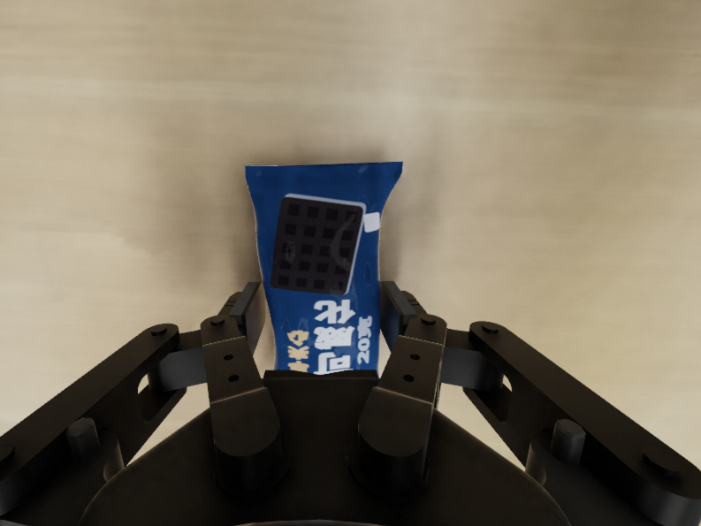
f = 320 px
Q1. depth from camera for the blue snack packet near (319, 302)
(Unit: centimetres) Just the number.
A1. 13.6

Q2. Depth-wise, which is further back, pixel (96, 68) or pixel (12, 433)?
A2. pixel (96, 68)

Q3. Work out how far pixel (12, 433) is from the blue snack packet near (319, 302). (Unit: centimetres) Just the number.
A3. 9.6

